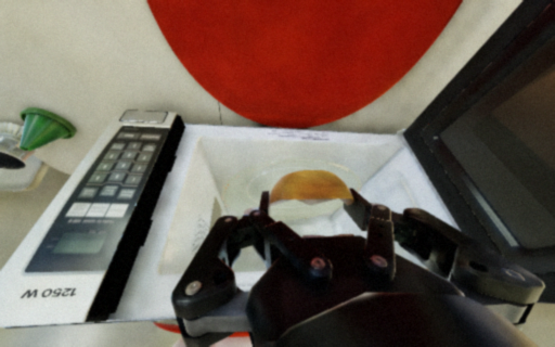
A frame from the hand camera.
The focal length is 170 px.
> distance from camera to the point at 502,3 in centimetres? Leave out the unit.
21.2
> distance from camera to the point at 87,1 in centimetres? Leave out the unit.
19.9
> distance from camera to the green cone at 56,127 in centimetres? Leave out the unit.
32.4
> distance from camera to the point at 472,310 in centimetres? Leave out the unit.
3.6
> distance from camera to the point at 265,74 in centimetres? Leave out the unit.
27.0
